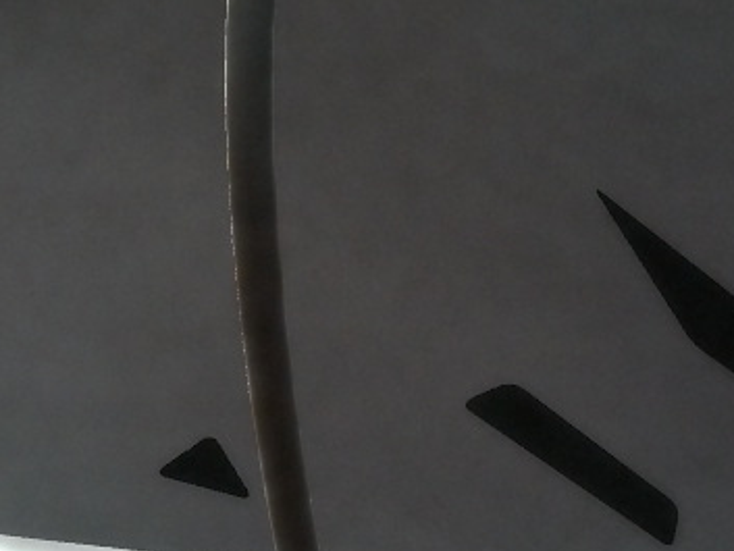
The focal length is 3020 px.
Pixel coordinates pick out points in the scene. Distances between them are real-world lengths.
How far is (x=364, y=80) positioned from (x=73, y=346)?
0.213 feet

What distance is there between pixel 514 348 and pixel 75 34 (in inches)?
3.10

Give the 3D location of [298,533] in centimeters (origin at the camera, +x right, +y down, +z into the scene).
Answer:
(-0.7, 2.5, 29.9)

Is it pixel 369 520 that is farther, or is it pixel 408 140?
pixel 369 520

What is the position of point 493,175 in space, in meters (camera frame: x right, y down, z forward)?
(0.018, -0.014, 0.426)

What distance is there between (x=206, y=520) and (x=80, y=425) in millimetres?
25

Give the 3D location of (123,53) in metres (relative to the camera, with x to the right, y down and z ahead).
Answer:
(-0.034, -0.031, 0.423)

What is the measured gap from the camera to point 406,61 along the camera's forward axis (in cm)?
41.8

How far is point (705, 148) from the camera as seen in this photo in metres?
0.419

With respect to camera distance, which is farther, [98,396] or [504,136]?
[98,396]

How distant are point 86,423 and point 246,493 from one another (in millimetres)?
27

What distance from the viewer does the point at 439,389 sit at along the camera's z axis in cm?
44.6

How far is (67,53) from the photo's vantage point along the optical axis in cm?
42.4

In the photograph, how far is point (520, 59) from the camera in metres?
0.416

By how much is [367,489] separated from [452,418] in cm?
1.9

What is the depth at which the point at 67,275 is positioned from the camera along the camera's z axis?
444mm

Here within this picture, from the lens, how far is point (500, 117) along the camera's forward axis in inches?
16.57

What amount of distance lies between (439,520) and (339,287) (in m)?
0.043

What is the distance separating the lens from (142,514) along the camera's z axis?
0.466 meters

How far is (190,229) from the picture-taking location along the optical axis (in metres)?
0.437
